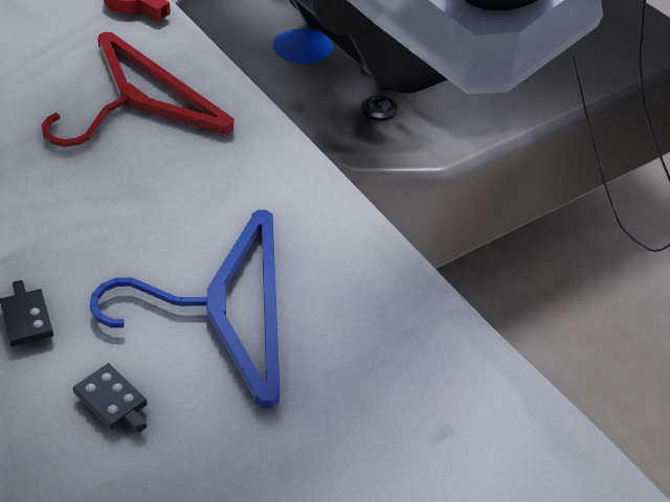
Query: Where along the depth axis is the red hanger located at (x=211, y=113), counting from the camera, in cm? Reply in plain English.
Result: Roughly 86.6cm from the viewpoint.
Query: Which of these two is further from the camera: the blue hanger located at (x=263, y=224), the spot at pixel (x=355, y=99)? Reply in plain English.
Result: I'd go with the spot at pixel (x=355, y=99).
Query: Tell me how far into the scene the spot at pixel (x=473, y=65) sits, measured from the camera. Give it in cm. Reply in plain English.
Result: I'd say 75.5cm.
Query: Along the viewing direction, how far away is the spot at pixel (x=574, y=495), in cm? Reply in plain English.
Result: The camera is 64.2cm from the spot at pixel (x=574, y=495).
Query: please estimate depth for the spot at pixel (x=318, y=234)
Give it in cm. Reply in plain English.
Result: It's roughly 79.2cm from the lens.
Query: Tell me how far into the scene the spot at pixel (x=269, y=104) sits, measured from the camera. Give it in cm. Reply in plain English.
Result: I'd estimate 91.1cm.
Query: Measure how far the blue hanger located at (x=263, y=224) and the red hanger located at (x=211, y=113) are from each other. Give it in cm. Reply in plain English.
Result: That's roughly 14.9cm.
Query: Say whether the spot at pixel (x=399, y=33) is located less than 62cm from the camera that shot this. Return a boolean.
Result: false
